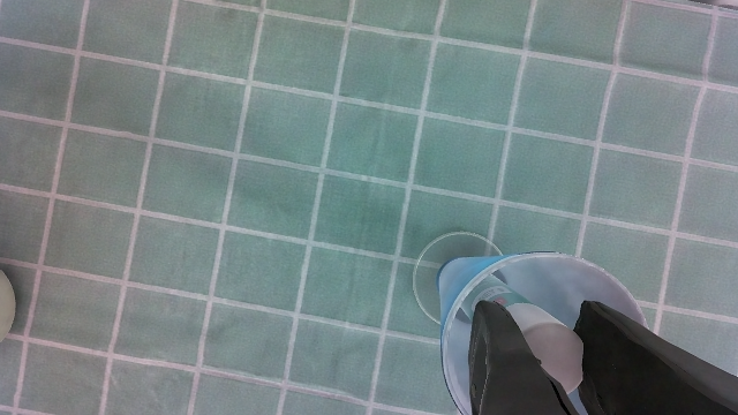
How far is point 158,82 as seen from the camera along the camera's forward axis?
0.24 meters

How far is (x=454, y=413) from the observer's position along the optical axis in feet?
0.78

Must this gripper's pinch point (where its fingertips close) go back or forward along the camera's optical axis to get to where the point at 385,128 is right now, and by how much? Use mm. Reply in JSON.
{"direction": "forward", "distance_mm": 121}

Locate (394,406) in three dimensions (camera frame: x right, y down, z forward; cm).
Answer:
(1.4, 10.5, 23.6)

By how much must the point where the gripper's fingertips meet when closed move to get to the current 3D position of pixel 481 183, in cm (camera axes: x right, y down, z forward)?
(1.5, -4.5, 11.9)

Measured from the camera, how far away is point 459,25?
0.775ft

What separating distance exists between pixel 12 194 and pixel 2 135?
0.03 m

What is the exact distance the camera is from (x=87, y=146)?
0.793 feet

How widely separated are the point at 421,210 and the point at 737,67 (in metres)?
0.18

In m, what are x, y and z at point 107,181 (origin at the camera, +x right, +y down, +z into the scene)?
(-0.142, -0.014, 0.242)

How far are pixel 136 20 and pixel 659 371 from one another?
274mm

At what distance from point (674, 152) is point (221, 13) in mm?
253

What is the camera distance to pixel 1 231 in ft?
0.80

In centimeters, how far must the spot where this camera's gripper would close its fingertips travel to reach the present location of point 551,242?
13.1

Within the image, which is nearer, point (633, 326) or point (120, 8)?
point (633, 326)

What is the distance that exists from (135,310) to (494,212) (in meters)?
0.20

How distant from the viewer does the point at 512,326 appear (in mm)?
99

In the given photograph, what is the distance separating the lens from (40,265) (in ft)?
0.79

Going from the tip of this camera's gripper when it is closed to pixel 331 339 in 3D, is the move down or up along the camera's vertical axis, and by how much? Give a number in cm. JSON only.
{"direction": "down", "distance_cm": 3.8}

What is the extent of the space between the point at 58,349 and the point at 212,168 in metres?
0.13

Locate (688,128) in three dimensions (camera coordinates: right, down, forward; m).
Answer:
(0.169, -0.042, 0.236)

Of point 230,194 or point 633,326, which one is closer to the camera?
point 633,326

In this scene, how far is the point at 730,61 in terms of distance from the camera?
9.22 inches

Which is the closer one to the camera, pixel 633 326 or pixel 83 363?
pixel 633 326

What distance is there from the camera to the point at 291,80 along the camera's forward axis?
240mm
